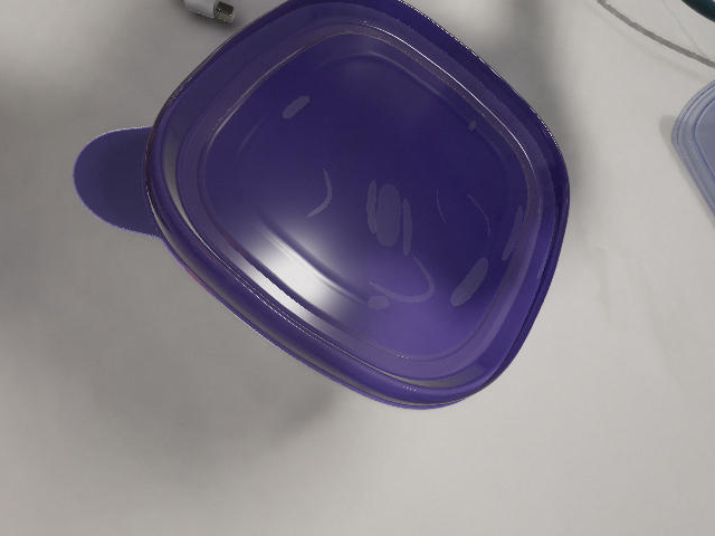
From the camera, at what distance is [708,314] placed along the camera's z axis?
180mm

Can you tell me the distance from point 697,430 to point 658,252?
0.094 meters

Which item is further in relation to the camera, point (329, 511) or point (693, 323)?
point (693, 323)

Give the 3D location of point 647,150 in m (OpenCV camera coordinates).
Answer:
(0.191, -0.078, 0.202)

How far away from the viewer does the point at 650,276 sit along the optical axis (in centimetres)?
17.1

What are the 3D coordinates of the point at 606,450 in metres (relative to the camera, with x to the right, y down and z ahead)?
(0.108, 0.081, 0.132)

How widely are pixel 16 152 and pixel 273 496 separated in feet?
0.450

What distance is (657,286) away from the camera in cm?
17.1

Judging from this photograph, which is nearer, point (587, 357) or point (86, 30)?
point (86, 30)

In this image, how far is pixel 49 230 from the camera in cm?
8.2

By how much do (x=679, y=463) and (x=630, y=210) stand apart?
0.435ft

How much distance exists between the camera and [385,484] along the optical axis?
98 millimetres

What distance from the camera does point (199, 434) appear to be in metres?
0.083

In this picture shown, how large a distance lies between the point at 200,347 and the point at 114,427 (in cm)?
3.0

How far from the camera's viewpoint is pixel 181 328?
8.8cm

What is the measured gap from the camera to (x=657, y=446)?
0.467 ft

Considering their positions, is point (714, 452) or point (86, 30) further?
point (714, 452)
